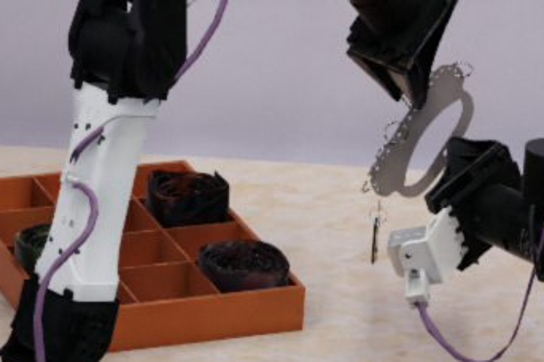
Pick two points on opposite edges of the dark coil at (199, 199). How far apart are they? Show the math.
Physical span: about 8.6 cm
Opposite edges: (146, 198), (228, 200)
Span in pixels = sqrt((228 - 146)^2 + (200 - 198)^2) = 82 px
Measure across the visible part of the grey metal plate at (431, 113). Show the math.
Physical span: about 14.0 cm
Opposite edges: (399, 193), (453, 63)
Span in pixels = sqrt((453 - 399)^2 + (193 - 63)^2) = 141 px
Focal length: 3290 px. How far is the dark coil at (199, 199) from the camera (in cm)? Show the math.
Distance = focal length * physical span / span in pixels = 3290 * 8.6 / 82 = 345.0 cm
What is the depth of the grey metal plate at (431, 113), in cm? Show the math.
Distance = focal length * physical span / span in pixels = 3290 * 14.0 / 141 = 326.7 cm
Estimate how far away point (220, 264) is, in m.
3.329
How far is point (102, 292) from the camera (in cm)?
298.2
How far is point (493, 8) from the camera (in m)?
3.709
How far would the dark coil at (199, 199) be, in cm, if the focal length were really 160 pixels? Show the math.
Distance = focal length * physical span / span in pixels = 160 * 8.6 / 82 = 16.8 cm
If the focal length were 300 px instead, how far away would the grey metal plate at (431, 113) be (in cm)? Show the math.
Distance = focal length * physical span / span in pixels = 300 * 14.0 / 141 = 29.8 cm
